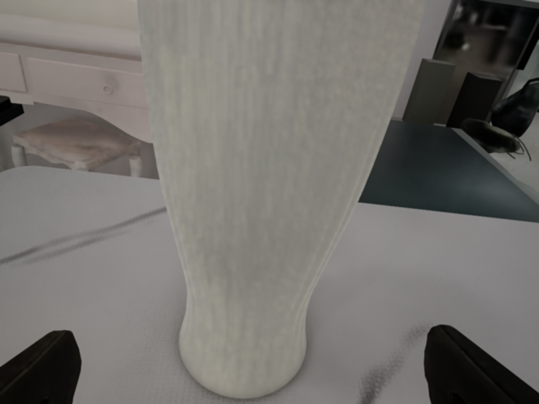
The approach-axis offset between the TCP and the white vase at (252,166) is 4 cm.
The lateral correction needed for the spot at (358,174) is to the right.
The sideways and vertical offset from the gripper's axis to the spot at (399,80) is 5 cm to the right and 6 cm up.
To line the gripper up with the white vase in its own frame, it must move 3 cm up.
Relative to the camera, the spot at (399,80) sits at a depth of 11 cm.
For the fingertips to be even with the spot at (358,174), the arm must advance 5 cm.
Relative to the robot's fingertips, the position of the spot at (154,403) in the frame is lower.
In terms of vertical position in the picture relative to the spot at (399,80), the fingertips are further down.
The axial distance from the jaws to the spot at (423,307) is 12 cm.
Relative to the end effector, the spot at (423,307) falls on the right.
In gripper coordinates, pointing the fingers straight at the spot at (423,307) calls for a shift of 12 cm to the right and 12 cm down.
